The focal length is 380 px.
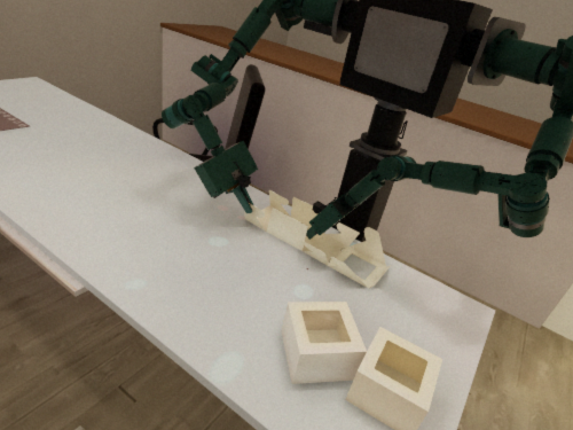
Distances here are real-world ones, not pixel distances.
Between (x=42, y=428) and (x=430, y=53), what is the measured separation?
5.555ft

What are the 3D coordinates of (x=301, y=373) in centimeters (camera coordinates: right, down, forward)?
(2.8, 27.5, 66.0)

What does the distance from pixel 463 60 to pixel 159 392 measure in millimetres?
1533

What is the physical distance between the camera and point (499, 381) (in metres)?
1.795

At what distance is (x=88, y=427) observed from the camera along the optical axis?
1339mm

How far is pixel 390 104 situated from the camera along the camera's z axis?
1140mm

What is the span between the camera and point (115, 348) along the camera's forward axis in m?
1.622

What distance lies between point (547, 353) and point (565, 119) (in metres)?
1.743

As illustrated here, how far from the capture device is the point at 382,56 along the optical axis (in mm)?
1089

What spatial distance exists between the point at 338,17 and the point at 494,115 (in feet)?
5.335

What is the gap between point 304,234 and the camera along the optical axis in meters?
0.994

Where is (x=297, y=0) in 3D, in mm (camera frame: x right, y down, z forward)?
(36, -672, 1211)

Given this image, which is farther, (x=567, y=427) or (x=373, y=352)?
(x=567, y=427)

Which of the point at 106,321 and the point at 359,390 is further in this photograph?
the point at 106,321

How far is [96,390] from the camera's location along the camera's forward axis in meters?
1.455

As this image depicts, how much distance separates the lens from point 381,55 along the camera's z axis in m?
1.090

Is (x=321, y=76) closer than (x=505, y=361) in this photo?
No
